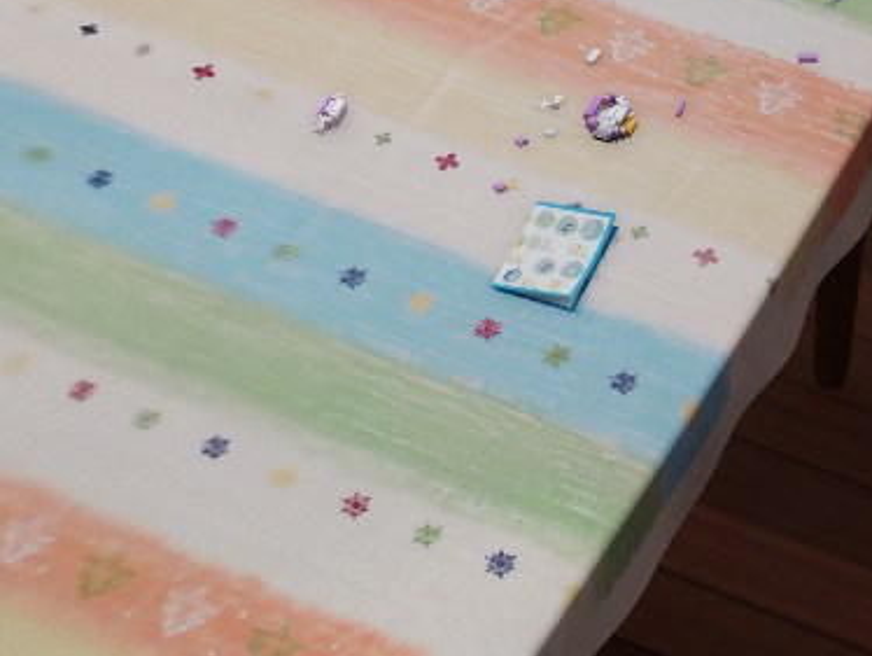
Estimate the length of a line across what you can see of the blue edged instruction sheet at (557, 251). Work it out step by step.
Real span: about 6.8 cm
Endpoints: (522, 233), (594, 271)
Apparent span = sqrt((594 - 522)^2 + (271 - 233)^2) = 81 px
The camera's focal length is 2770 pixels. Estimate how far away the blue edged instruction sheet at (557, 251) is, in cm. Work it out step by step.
Depth = focal length * real span / apparent span = 2770 * 6.8 / 81 = 232.5 cm
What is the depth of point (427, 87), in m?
2.330
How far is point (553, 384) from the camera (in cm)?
210.5
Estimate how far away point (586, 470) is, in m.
2.047
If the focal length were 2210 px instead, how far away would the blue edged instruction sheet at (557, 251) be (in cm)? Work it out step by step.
Depth = focal length * real span / apparent span = 2210 * 6.8 / 81 = 185.5 cm
